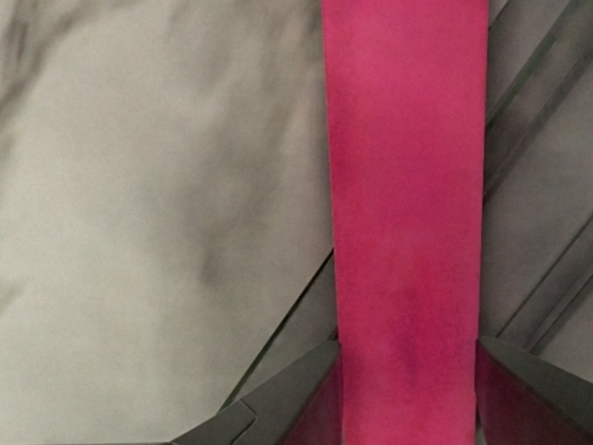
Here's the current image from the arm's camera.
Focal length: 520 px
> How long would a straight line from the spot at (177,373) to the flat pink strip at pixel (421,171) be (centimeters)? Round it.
They're about 7 centimeters apart.
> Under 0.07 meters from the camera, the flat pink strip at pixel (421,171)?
No.
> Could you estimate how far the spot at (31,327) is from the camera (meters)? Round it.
It's roughly 0.12 meters from the lens.
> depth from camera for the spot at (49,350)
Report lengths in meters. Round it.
0.12 meters.
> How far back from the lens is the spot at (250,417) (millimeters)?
I'd say 68 millimeters.
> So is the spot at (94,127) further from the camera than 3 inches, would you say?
Yes.
